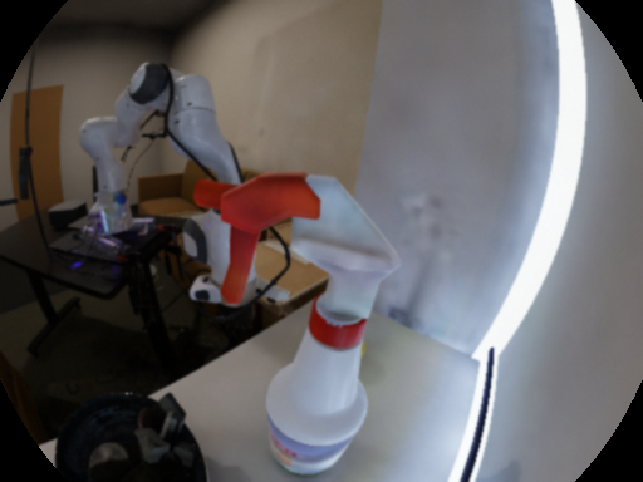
The 3D distance between point (x=406, y=116) and the spray bottle at (x=307, y=438) comes to 47.0 centimetres.
Point (x=118, y=267) is at a depth of 53.8 centimetres.
Relative to the camera, the spray bottle at (x=307, y=438) sits at a depth of 12.9 centimetres.
Weighing point (x=372, y=481) against point (x=406, y=116) for camera distance, the nearer is point (x=372, y=481).
In this photo, of point (x=420, y=133) and point (x=127, y=340), the one closer to the camera is point (x=420, y=133).
